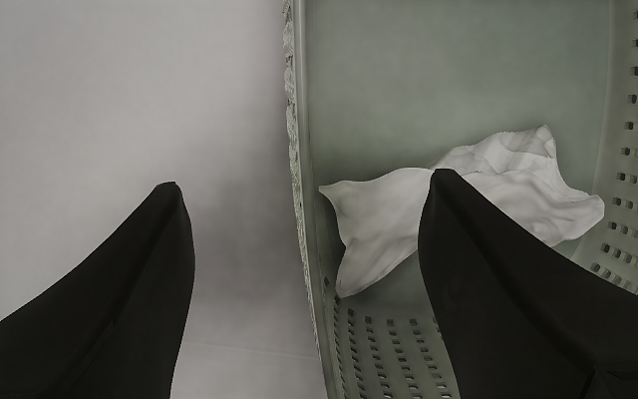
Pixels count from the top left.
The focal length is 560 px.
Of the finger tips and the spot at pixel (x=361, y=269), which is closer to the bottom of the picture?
the spot at pixel (x=361, y=269)

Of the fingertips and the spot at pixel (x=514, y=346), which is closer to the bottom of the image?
the spot at pixel (x=514, y=346)

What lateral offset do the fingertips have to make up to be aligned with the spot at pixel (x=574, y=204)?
right: 9.8 cm

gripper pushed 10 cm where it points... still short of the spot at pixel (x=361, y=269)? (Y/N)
N

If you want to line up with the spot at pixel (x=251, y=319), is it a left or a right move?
left

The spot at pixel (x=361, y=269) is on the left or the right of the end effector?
right

